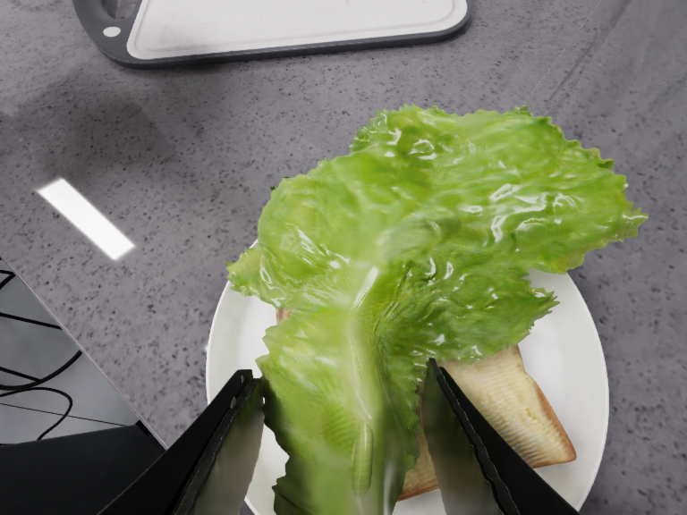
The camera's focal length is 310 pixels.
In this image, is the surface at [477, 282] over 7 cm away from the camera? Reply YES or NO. YES
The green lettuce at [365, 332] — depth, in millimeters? 101
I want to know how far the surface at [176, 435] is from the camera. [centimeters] 15.4
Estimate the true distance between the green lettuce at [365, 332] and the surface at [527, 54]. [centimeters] 27.0
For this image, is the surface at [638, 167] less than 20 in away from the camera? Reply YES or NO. YES
